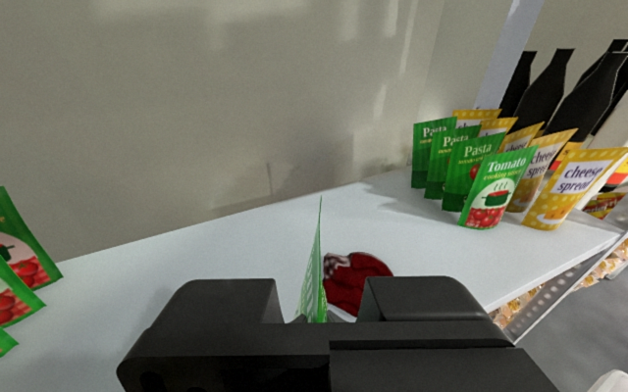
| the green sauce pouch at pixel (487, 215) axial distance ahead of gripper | 250 mm |
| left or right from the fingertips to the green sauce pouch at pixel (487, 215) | Right |
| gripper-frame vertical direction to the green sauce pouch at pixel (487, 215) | Down |
